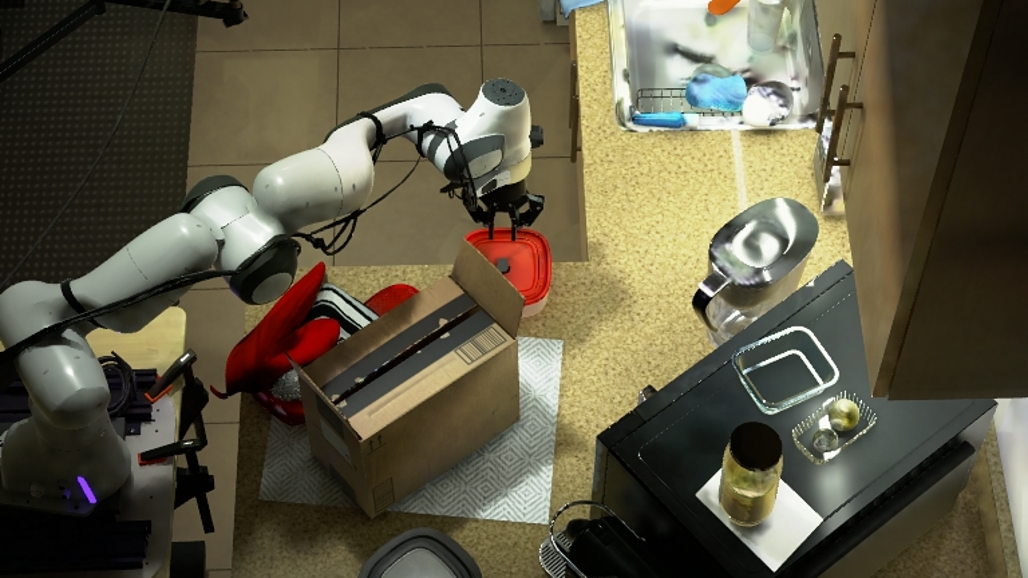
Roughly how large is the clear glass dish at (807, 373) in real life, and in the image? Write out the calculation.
Actual size ~ 13.3 cm
Edges: (745, 388), (823, 349)
Size in pixels = sqrt((823 - 745)**2 + (388 - 349)**2) = 87 px
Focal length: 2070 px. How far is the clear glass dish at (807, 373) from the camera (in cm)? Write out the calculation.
Distance = focal length * actual size / size in pixels = 2070 * 13.3 / 87 = 316.4 cm
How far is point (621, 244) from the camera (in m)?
3.688
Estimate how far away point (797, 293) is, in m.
3.270
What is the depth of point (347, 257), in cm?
470.2
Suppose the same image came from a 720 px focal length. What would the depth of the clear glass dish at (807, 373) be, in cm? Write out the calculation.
Distance = focal length * actual size / size in pixels = 720 * 13.3 / 87 = 110.1 cm
